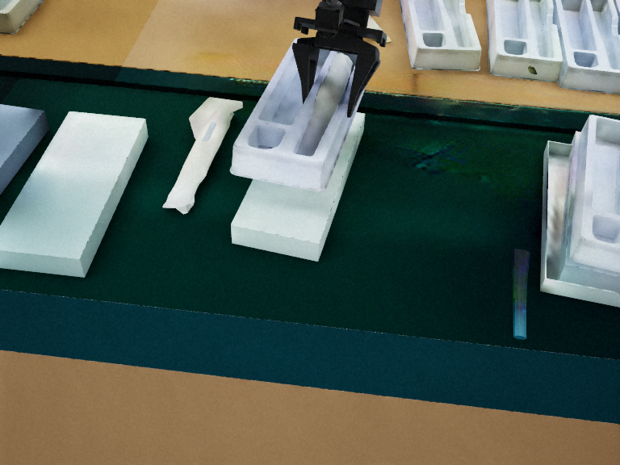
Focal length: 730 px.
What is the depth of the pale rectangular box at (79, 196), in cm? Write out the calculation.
Physical size ≈ 11.6 cm
Edges: (30, 174), (114, 212)
Size in the image = √((114 - 30)² + (212 - 174)²) = 92 px
Distance from the camera = focal length · physical size / size in the image = 730 · 11.6 / 92 = 92.0 cm
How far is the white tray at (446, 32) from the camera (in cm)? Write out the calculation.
Physical size ≈ 12.2 cm
Edges: (405, 35), (477, 35)
Size in the image = 477 - 405 = 72 px
Distance from the camera = focal length · physical size / size in the image = 730 · 12.2 / 72 = 123.7 cm
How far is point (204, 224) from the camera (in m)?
0.899
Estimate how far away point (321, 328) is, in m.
0.779
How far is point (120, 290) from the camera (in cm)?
81.9
